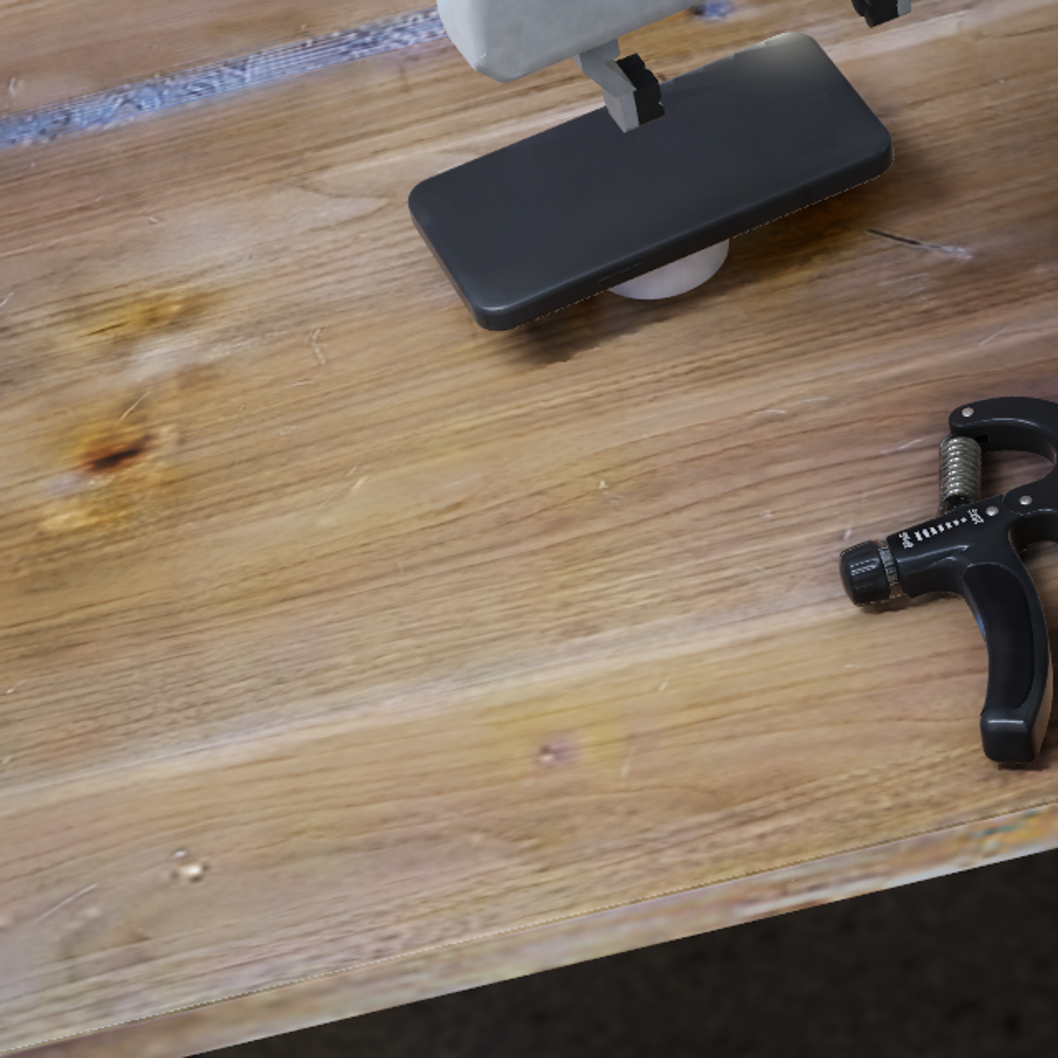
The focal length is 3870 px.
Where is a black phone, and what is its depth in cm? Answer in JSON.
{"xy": [615, 185], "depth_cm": 141.6}
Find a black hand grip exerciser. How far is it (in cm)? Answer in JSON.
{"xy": [984, 566], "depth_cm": 127.9}
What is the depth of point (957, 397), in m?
1.365
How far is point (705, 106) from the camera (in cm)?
143.8
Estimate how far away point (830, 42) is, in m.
1.510
